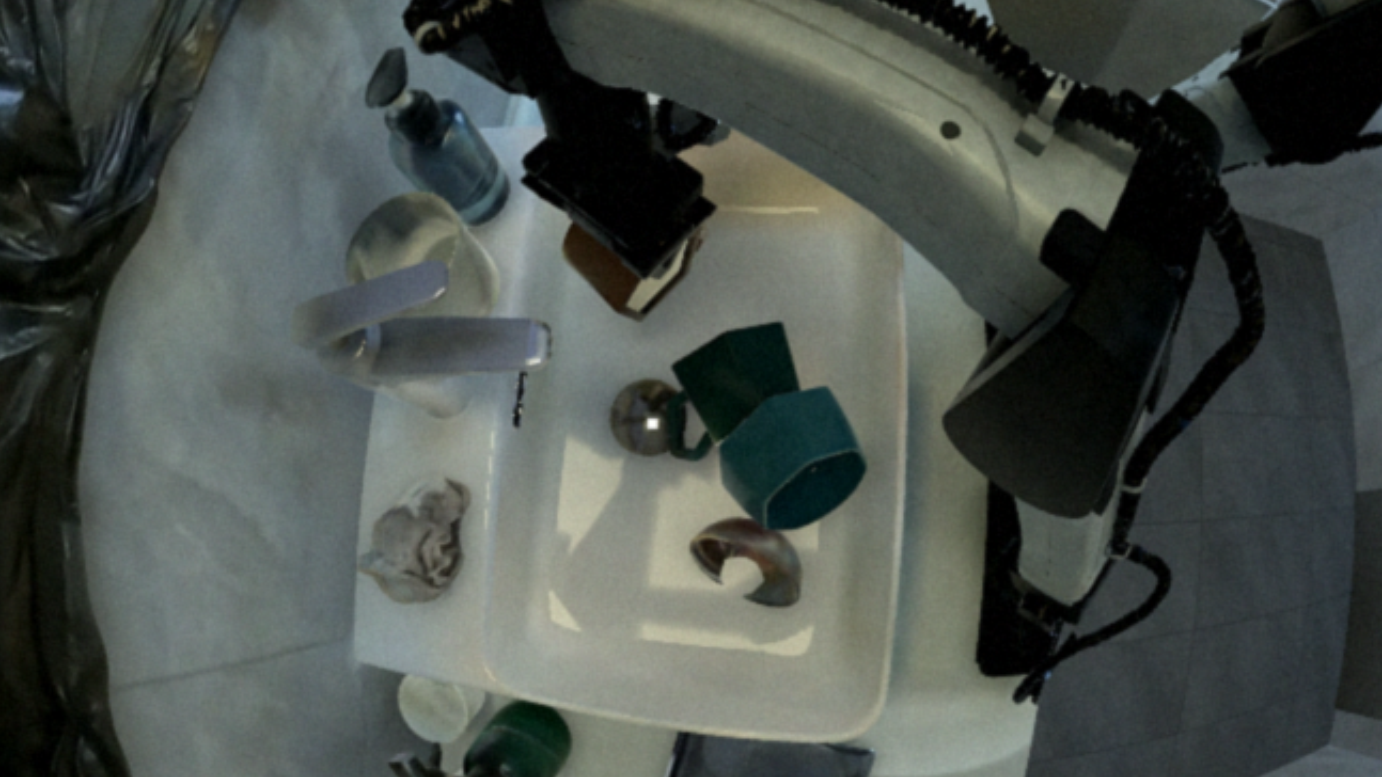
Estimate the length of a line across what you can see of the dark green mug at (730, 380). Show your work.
Physical size ≈ 12.0 cm
Endpoints: (668, 424), (788, 340)
Size in pixels = √((788 - 668)² + (424 - 340)²) = 146 px
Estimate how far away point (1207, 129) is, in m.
0.11
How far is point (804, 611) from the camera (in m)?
0.46
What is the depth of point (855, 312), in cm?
49.9
